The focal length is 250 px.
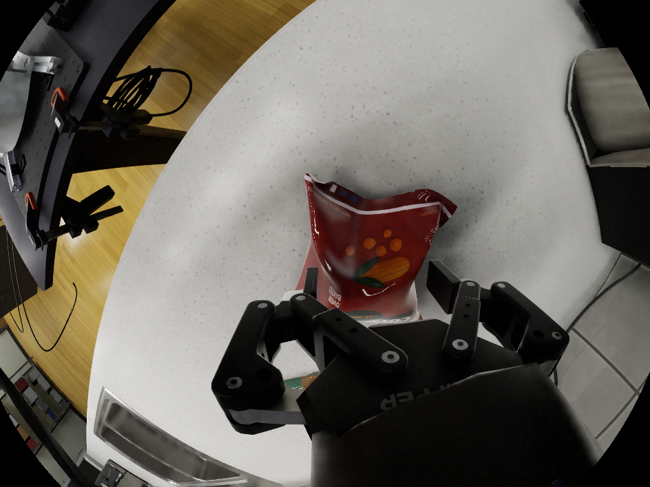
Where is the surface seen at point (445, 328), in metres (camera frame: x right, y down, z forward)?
(0.050, 0.035, 0.089)

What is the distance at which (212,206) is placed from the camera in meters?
0.21

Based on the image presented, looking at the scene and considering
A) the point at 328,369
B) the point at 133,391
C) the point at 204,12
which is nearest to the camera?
the point at 328,369

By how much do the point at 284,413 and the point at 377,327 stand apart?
0.05 metres

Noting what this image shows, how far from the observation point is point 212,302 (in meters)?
0.24

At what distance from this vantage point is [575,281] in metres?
0.25

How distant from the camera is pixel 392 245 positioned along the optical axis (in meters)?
0.16

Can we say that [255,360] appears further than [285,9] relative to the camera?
No

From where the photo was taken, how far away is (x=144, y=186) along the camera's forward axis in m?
1.03

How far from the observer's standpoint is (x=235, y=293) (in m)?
0.24

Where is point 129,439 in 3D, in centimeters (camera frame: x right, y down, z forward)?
(-68.2, 70.2, 46.4)

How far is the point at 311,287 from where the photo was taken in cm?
13.0

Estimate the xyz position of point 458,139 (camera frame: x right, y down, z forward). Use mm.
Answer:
(126, -97, 193)

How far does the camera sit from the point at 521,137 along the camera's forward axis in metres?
0.19

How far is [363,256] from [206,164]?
16.2 cm

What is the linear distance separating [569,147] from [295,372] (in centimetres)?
46.2

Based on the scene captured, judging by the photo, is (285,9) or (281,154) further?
(285,9)

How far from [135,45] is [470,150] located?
1.341 feet

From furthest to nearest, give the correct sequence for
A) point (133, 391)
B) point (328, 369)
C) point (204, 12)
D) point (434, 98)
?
point (204, 12), point (133, 391), point (434, 98), point (328, 369)

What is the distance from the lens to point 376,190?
0.21 meters

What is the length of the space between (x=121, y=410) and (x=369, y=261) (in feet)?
3.38

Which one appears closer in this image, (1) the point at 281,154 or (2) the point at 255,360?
(2) the point at 255,360

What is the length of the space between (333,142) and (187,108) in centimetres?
112.9
